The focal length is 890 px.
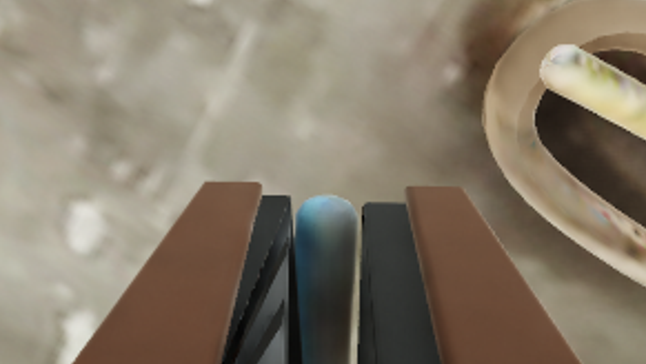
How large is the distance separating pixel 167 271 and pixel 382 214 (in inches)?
0.68

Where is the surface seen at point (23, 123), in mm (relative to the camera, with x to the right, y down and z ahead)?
(-40, -8, 119)

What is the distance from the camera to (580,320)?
12.6 cm

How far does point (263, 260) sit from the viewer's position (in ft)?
0.172

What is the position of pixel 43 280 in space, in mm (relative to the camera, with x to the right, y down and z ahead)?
(-40, 14, 126)

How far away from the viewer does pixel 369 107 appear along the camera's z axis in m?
0.117

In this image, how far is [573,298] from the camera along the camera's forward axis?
0.125 metres

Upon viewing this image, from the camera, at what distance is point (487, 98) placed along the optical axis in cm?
10.7

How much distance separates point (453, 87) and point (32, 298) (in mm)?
66

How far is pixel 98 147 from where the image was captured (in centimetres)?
12.0

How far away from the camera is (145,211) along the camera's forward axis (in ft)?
0.402

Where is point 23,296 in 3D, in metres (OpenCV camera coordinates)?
(-0.043, 0.016, 0.127)

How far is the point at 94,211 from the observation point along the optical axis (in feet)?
0.403

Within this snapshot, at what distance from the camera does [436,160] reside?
119mm

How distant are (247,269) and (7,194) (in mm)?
81
